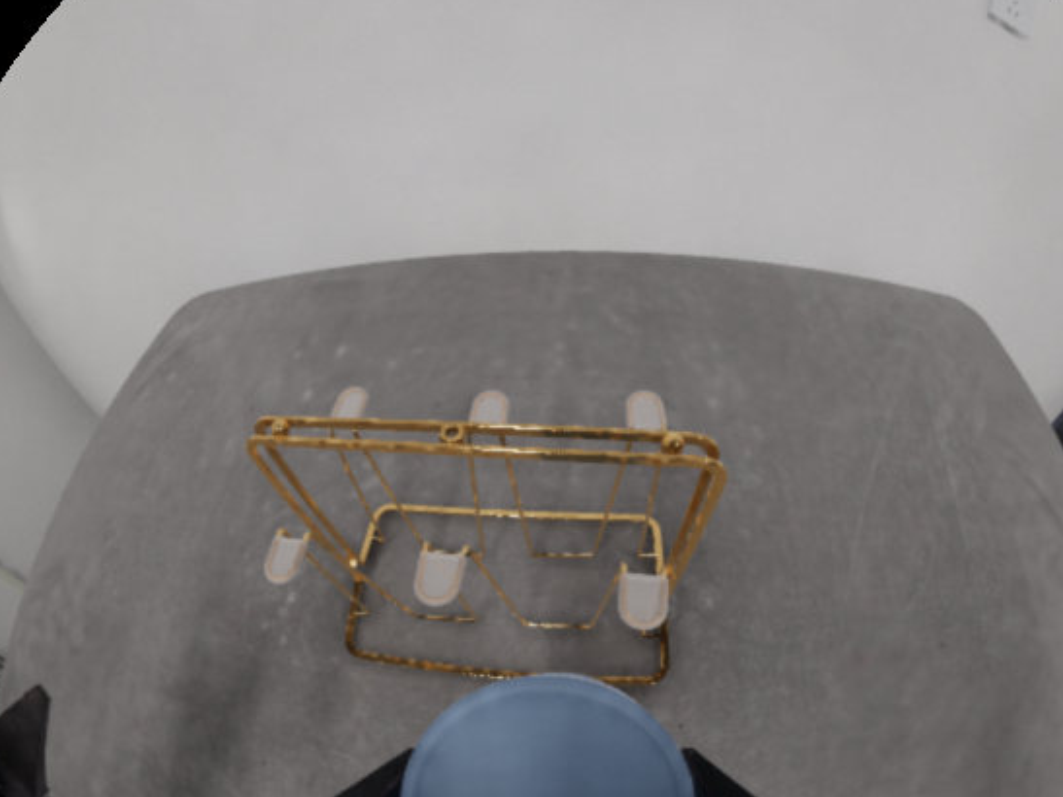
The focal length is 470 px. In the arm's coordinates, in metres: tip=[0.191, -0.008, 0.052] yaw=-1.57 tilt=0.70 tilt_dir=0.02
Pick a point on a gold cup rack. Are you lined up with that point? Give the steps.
Gold cup rack: at (651, 613)
Going straight down, the gripper lands at: (559, 763)
Gap right in the picture ≈ 0.036 m
Gap up in the picture ≈ 0.058 m
Picture right, in the arm's axes = (cos(yaw), sin(yaw)) = (cos(-1.57), sin(-1.57)) = (0.001, -1.000)
Picture up, in the arm's axes = (-sin(yaw), cos(yaw)) = (1.000, 0.001)
Move = gap right · picture right + gap up · picture up = 0.036 · (0.001, -1.000) + 0.058 · (1.000, 0.001) = (0.058, -0.036) m
New position = tip + move = (0.191, -0.008) + (0.058, -0.036) = (0.249, -0.044) m
Length of the move = √(0.058² + (-0.036)²) = 0.068 m
Lined up (within 0.02 m)? 0.068 ≥ 0.02, so no
